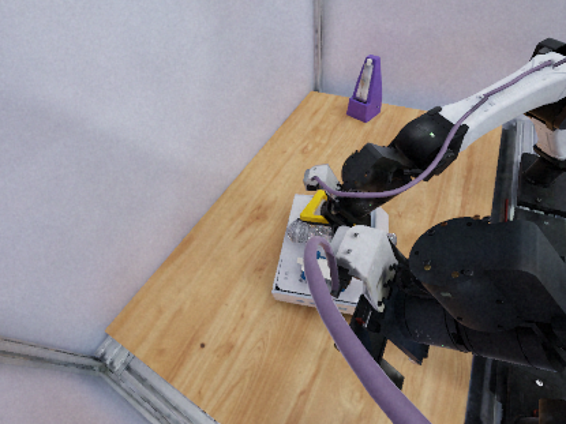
Q1. which one closer to camera, the purple metronome @ (371, 79) or the surface at (419, 319)?
1) the surface at (419, 319)
2) the purple metronome @ (371, 79)
A1. 1)

Q2. How far is the surface at (473, 197) from where the picture was taken?
1) 371 mm
2) 709 mm
3) 194 mm
A2. 2)

Q3. Tell me whether the surface at (363, 68) is closer to the camera than the surface at (164, 37).
1) No
2) Yes
A3. 1)

Q4. From the purple metronome @ (371, 79), how far is the surface at (207, 72)?
1) 548 mm
2) 4166 mm
3) 1077 mm
4) 2119 mm
A4. 1)

